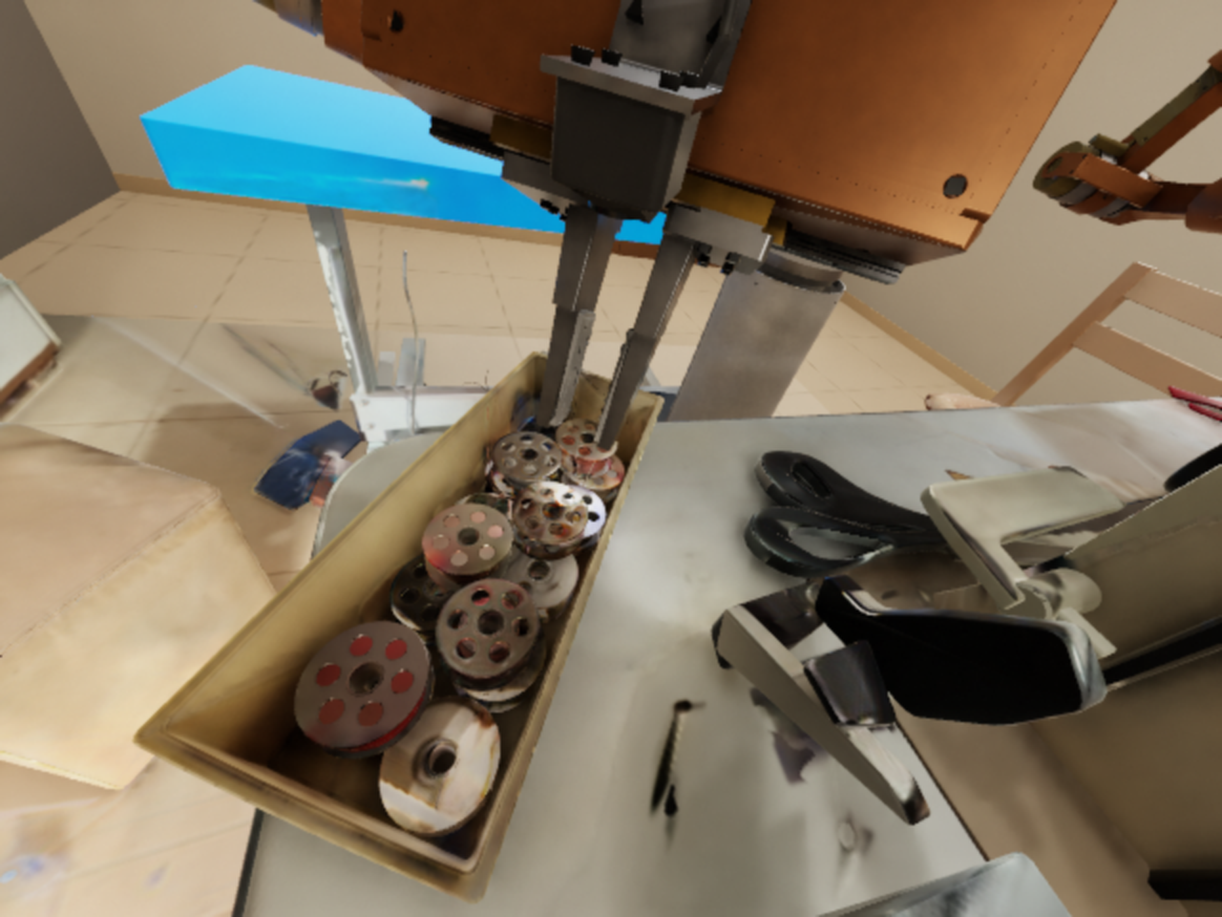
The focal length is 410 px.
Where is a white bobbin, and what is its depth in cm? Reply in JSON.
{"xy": [447, 793], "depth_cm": 9.1}
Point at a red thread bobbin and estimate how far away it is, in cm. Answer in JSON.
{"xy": [359, 654], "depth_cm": 9.7}
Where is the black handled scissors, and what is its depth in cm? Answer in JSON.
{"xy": [806, 512], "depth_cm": 18.8}
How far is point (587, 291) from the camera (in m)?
0.128
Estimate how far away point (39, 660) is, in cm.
44.5
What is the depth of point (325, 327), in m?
1.520
